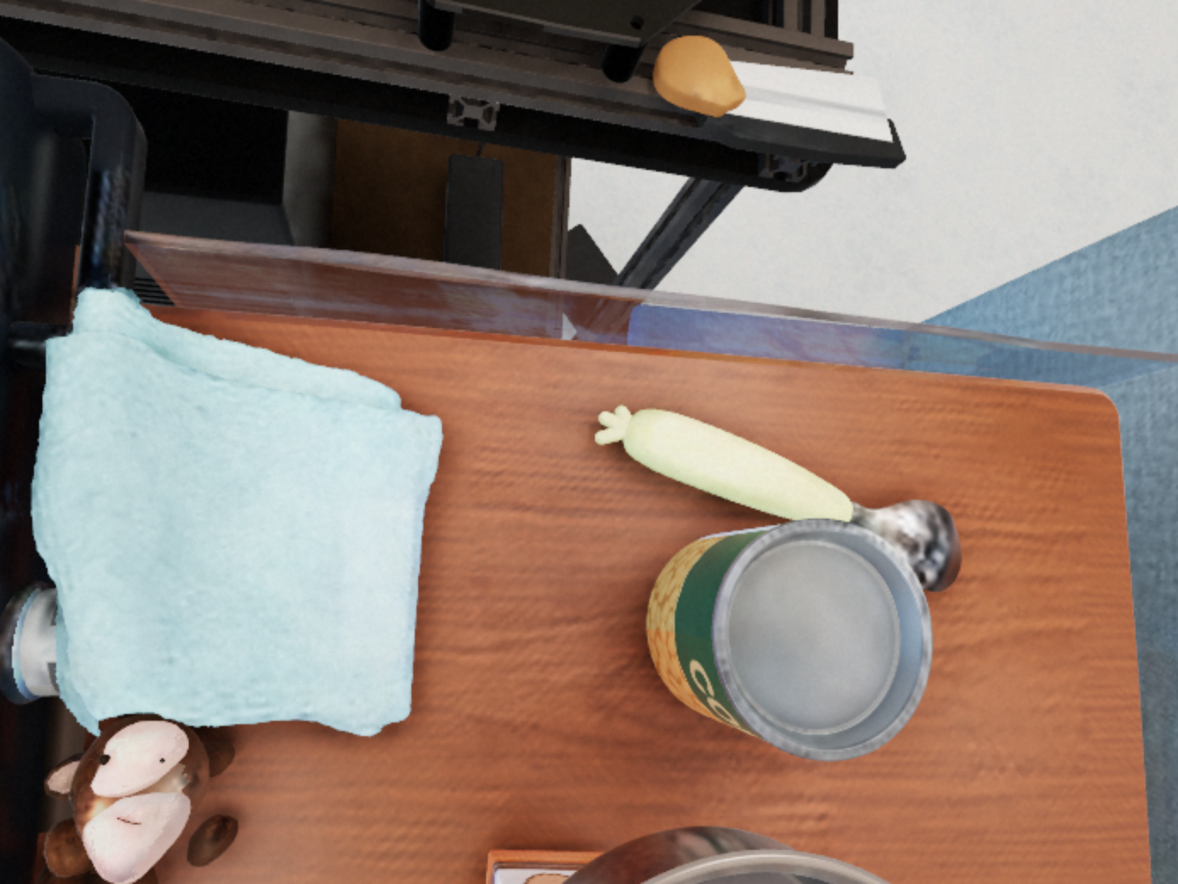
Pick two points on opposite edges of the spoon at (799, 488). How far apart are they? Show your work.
Real size ≈ 13.8 cm
Edge pixels: (615, 408), (962, 560)
Apparent size = √((962 − 615)² + (560 − 408)²) = 379 px
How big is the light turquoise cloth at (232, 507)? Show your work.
Real size ≈ 11.4 cm
Edge pixels: (211, 725), (248, 345)
Apparent size = √((248 − 211)² + (725 − 345)²) = 382 px
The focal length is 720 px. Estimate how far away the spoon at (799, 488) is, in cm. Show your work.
Distance = focal length × real size ÷ apparent size = 720 × 13.8 ÷ 379 = 26.2 cm
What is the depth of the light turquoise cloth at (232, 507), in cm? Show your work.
Distance = focal length × real size ÷ apparent size = 720 × 11.4 ÷ 382 = 21.5 cm
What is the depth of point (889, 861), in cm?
25.4
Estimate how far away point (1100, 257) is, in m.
0.377
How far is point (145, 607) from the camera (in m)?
0.187
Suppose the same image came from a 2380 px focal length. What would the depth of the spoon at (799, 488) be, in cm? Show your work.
Distance = focal length × real size ÷ apparent size = 2380 × 13.8 ÷ 379 = 86.7 cm
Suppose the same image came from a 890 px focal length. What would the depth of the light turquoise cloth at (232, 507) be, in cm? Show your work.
Distance = focal length × real size ÷ apparent size = 890 × 11.4 ÷ 382 = 26.6 cm
